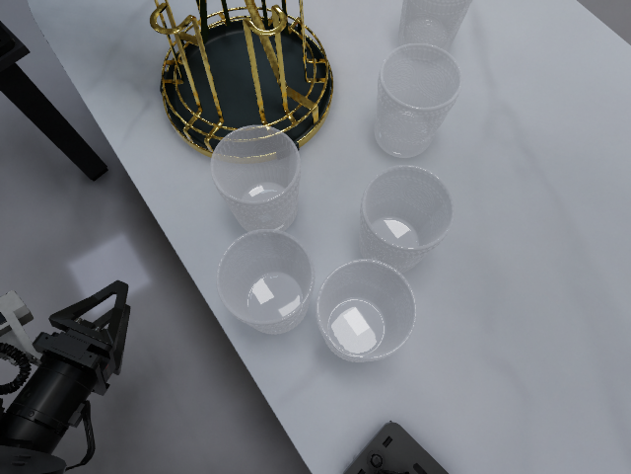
<question>If I'm looking through this camera, how far away is the clear cup at [262, 265]? Spell it out.</question>
<answer>four hundred twenty-two millimetres</answer>
<question>Work out how far the clear cup at [262, 265] is from the point at [564, 125]. Spell it out.</question>
<answer>three hundred eighty-five millimetres</answer>
<question>depth check: the point at [227, 234] beyond the point at [108, 419]?</question>
<answer>no</answer>
<question>how far between the cup rack at [289, 89] and the point at [108, 419]
Spell it out.</question>
<answer>six hundred thirty-three millimetres</answer>
<question>Check whether the distance from the camera to the cup rack at [289, 89] is below 940 millimetres.</question>
<answer>yes</answer>
<question>how far is the point at [13, 361] from the point at [121, 140] in real life
Spell it out.</question>
<answer>two hundred fifty-eight millimetres</answer>
<question>Determine whether the point at [121, 140] is positioned at a distance of less than 200 millimetres from the camera.</question>
<answer>no</answer>
